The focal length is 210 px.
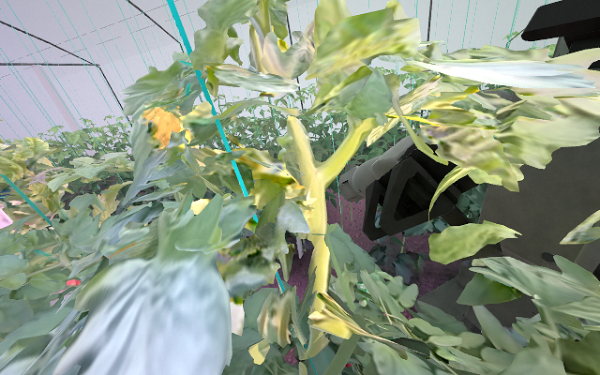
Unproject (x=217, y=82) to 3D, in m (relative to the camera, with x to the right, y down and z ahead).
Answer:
(-0.041, -0.052, 0.104)

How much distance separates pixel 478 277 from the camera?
13.75 inches

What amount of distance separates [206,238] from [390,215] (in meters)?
0.166

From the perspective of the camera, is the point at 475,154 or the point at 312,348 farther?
the point at 312,348

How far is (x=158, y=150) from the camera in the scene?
13.8cm

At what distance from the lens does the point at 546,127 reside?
0.379 ft

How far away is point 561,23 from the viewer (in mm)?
338

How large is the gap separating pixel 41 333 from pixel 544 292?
525 millimetres

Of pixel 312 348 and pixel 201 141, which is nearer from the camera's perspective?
pixel 201 141

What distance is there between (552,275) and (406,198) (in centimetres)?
22.5

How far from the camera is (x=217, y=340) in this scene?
0.054 m

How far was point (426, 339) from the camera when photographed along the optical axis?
0.202 m

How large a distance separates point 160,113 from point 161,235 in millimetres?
78

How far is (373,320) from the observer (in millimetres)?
236

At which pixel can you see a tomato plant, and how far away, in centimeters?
(334, 314), 12.3 centimeters

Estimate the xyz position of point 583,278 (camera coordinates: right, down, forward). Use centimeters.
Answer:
(36.6, 11.8, 26.8)

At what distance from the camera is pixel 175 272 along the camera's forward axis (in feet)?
0.237
